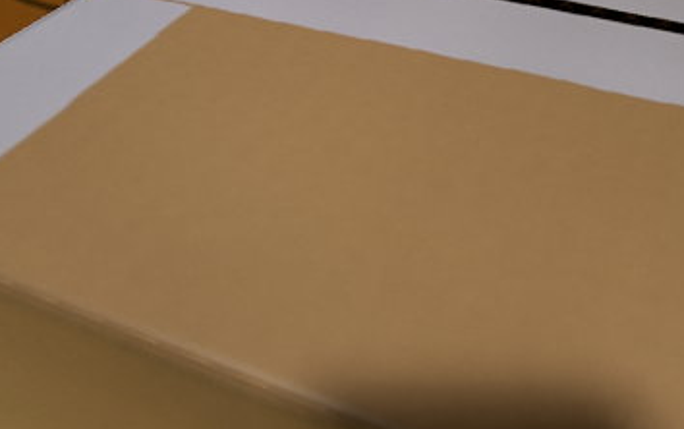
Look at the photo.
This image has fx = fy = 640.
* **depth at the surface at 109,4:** 15.7 centimetres
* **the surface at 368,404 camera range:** 7.9 centimetres
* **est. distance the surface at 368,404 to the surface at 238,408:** 1.9 centimetres
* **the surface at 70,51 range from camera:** 14.0 centimetres
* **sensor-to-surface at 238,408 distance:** 8.5 centimetres
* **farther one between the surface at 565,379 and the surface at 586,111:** the surface at 586,111
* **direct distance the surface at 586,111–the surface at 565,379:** 6.7 centimetres
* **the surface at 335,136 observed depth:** 12.1 centimetres
